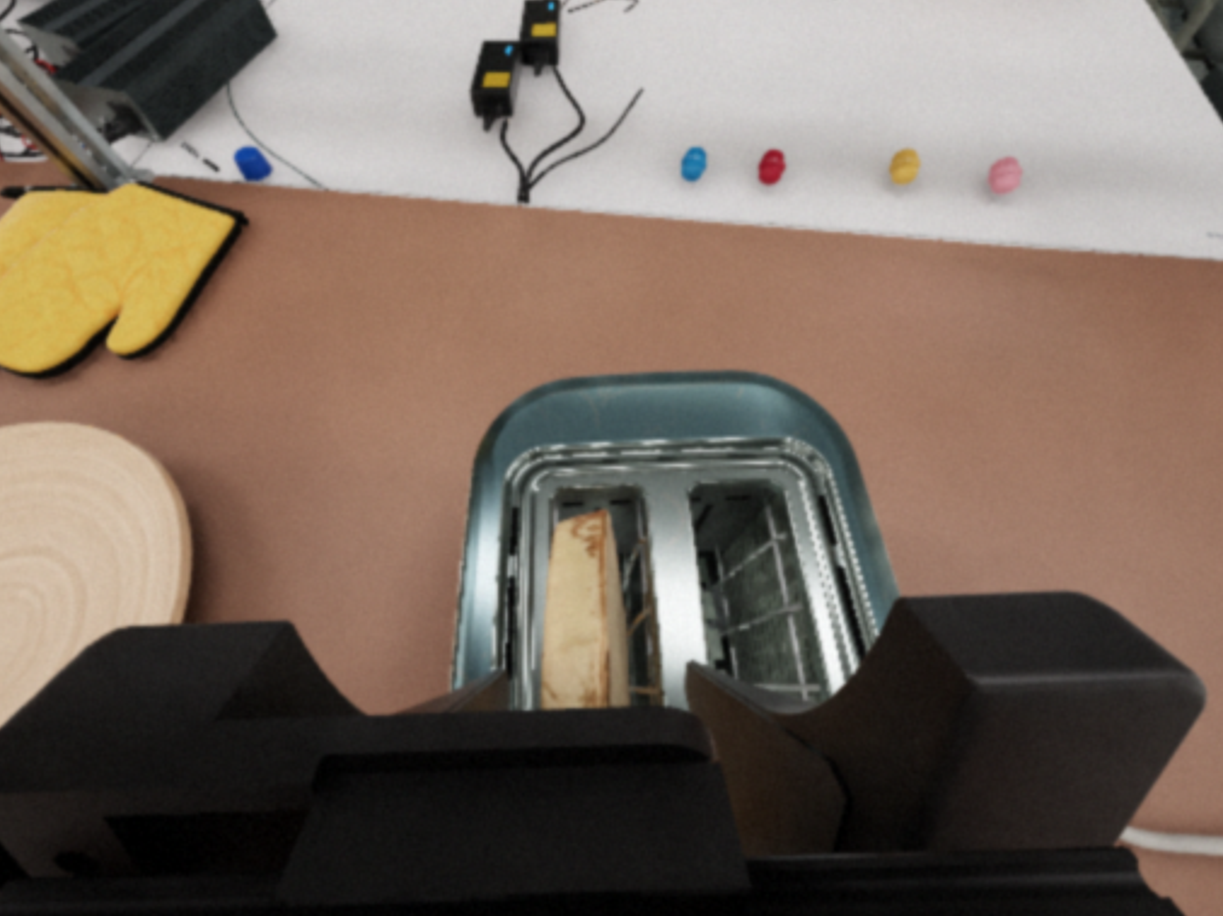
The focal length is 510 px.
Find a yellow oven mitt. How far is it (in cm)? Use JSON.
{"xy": [146, 286], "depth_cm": 46.9}
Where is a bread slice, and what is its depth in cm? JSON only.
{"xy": [583, 648], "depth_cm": 14.2}
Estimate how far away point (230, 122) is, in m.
0.637
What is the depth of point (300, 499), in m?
0.390
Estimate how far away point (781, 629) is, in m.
0.220
